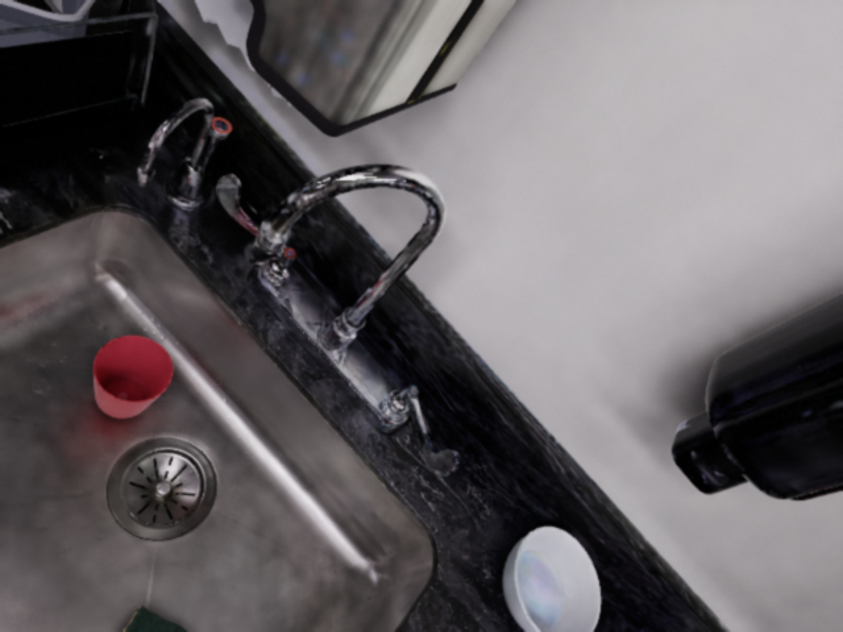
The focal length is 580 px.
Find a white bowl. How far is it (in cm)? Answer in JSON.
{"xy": [549, 589], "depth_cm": 65.8}
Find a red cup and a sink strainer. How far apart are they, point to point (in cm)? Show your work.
Red cup: at (125, 366), depth ≈ 67.7 cm
Sink strainer: at (175, 482), depth ≈ 68.4 cm
Offset across the image ≈ 14.7 cm
Depth offset = 68.4 − 67.7 = 0.7 cm
Straight-line distance = √(offset across the image² + depth offset²) = √(14.7² + 0.7²) = 14.7 cm
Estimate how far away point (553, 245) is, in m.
0.54
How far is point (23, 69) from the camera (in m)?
0.50
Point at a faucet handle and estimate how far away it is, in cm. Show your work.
Location: (227, 183)
Edge pixels: (223, 176), (244, 227)
Apparent size = √((244 − 223)² + (227 − 176)²) = 55 px
Actual size ≈ 6.0 cm
Distance = focal length × actual size / apparent size = 580 × 6.0 / 55 = 63.3 cm
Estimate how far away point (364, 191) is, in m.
0.63
